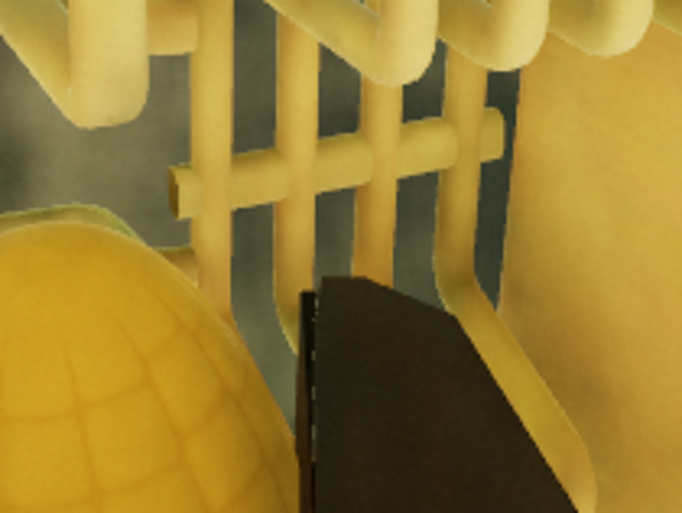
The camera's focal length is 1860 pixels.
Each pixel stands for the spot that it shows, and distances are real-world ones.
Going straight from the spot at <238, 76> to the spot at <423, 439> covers 3.4 inches.
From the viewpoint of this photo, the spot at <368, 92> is 6.9 inches away.
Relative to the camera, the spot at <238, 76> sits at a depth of 7.5 inches.
